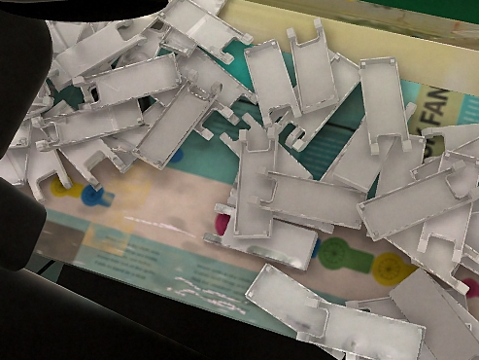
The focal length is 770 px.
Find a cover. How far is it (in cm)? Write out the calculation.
Position in the image: (373, 336)
Edges: (356, 354), (367, 312)
Span in the image = sqrt((367 - 356)**2 + (354 - 312)**2) = 43 px
Real span ~ 3.7 cm
Distance from the camera = focal length * real span / span in the image = 770 * 3.7 / 43 = 66.3 cm
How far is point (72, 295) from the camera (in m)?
0.64
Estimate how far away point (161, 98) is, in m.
0.80
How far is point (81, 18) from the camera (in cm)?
26.1
